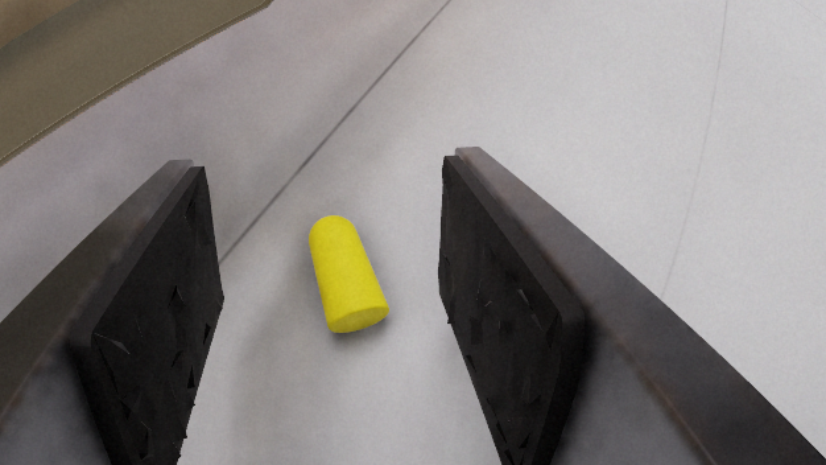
[INFO] the yellow foam earplug seen at 341,256 maximum length: 0.024 meters
[INFO] the yellow foam earplug seen at 341,256 z distance from camera: 0.102 meters
[INFO] width across the yellow foam earplug seen at 341,256: 0.011 meters
